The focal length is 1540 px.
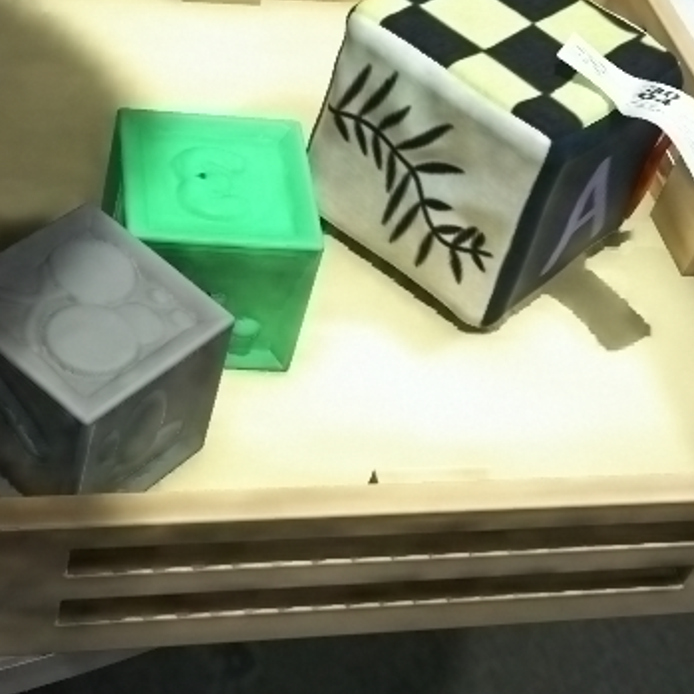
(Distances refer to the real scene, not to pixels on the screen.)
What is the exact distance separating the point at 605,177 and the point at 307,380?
0.113 meters

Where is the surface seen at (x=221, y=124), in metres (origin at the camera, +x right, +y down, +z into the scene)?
(-0.036, -0.065, 0.444)

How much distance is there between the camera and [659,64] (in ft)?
1.512

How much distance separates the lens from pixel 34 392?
368 millimetres

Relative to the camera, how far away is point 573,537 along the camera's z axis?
1.304ft

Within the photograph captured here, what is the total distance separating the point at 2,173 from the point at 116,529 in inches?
6.94

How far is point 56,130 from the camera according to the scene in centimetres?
50.1

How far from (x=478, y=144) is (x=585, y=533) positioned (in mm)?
115

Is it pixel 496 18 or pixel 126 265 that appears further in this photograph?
pixel 496 18

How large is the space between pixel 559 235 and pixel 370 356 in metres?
0.069

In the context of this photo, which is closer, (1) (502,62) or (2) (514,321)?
(1) (502,62)

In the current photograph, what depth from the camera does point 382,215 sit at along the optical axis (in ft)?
1.564

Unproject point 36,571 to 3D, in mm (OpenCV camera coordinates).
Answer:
(-70, 51, 350)

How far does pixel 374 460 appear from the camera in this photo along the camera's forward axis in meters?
0.438

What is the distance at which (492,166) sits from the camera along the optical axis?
17.36 inches

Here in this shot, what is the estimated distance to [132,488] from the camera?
406 millimetres

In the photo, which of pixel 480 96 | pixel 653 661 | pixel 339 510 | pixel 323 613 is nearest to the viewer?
pixel 339 510
